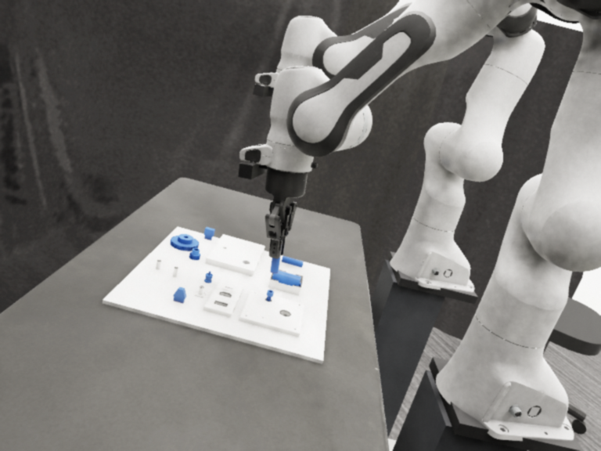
| depth reading for the thick blue cylinder @ (282, 279) | 1.002 m |
| line length the large blue gear @ (178, 243) to the thick blue cylinder @ (282, 279) | 0.251 m |
| farther of the large blue gear @ (178, 243) and the point at (420, 10) | the large blue gear @ (178, 243) |
| the point at (163, 193) depth value | 1.385 m |
